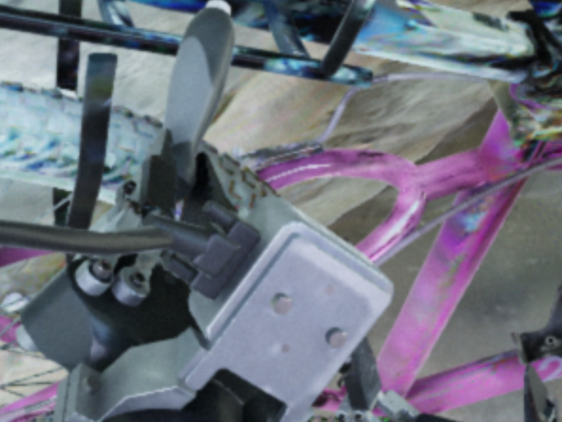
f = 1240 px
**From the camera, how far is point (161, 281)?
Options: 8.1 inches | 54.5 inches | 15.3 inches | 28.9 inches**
15.3 inches

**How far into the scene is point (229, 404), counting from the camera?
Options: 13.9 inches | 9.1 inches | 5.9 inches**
13.9 inches

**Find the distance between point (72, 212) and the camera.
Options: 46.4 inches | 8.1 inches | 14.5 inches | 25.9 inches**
25.9 inches

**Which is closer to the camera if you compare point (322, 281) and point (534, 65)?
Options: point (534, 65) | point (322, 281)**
point (322, 281)

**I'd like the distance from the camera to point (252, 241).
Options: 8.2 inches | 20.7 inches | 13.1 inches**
13.1 inches

